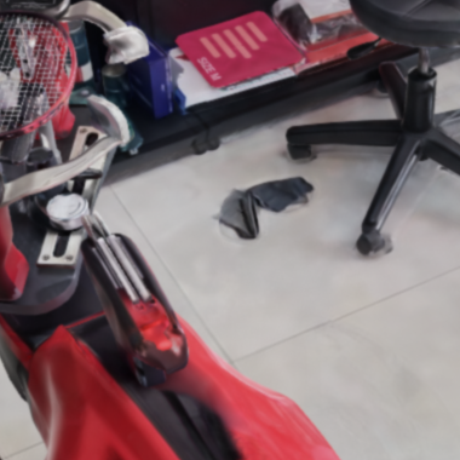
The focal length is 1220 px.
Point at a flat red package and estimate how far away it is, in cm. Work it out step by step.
Position in the image: (229, 53)
Endpoints: (192, 63), (283, 35)
Apparent span = sqrt((283 - 192)**2 + (63 - 35)**2) = 95 px
Real span ~ 25.6 cm
Depth = focal length * real span / apparent span = 1220 * 25.6 / 95 = 328.8 cm
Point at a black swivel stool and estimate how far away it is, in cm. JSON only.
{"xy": [458, 1], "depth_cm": 255.4}
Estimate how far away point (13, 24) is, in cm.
155.8
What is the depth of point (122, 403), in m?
1.305
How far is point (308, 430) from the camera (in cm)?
136.8
